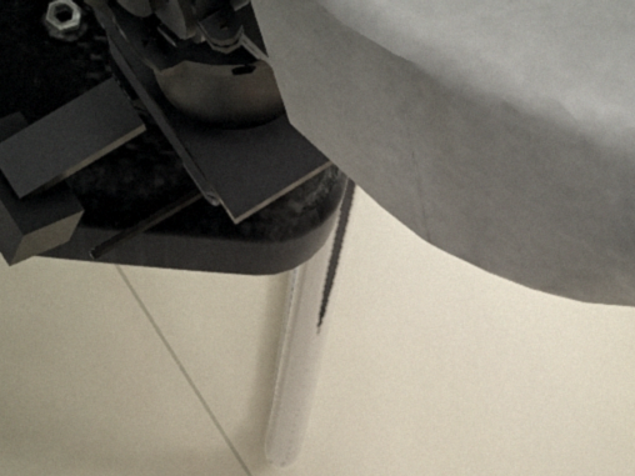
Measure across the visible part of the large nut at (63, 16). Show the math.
Physical span ≈ 1.4 cm
Edges: (46, 16), (80, 16)
Span in the image = 80 - 46 = 34 px
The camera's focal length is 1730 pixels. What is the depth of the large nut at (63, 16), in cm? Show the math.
Distance from the camera = focal length · physical span / span in the image = 1730 · 1.4 / 34 = 71.2 cm
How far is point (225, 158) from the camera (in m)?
0.590
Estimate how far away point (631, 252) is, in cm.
39.7
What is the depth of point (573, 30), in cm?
38.2
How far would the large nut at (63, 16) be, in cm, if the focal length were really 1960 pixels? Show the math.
Distance from the camera = focal length · physical span / span in the image = 1960 · 1.4 / 34 = 80.7 cm
